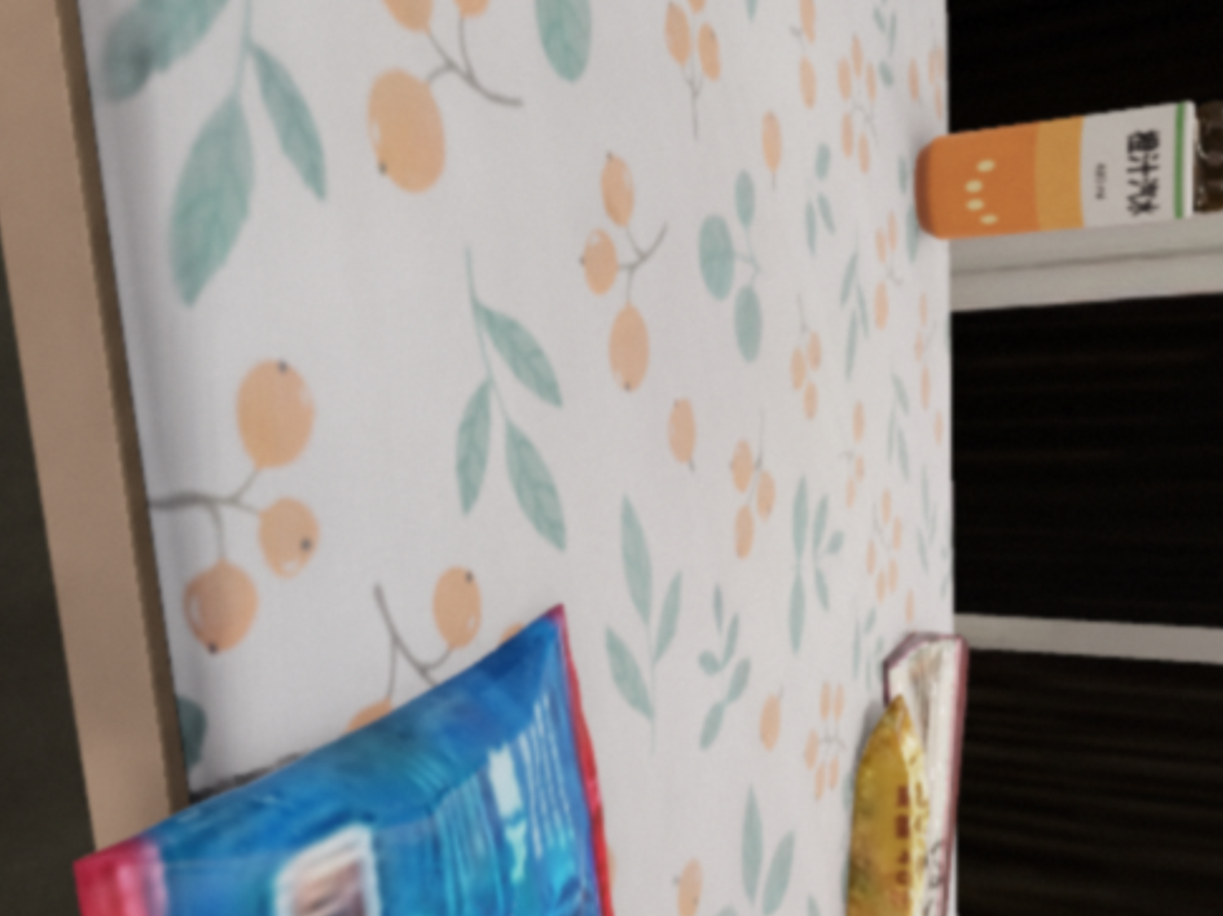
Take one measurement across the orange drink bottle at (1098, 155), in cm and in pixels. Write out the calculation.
Physical size ~ 6.3 cm
Edge pixels: (1093, 115), (1108, 226)
Size in the image = sqrt((1108 - 1093)**2 + (226 - 115)**2) = 112 px
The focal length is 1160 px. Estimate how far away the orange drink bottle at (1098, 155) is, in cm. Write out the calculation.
Depth = focal length * physical size / size in the image = 1160 * 6.3 / 112 = 65.2 cm
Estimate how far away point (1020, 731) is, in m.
1.347
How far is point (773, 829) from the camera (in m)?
0.507
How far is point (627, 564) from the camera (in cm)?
37.3
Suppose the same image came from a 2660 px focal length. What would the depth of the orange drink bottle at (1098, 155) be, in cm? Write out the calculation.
Depth = focal length * physical size / size in the image = 2660 * 6.3 / 112 = 149.6 cm
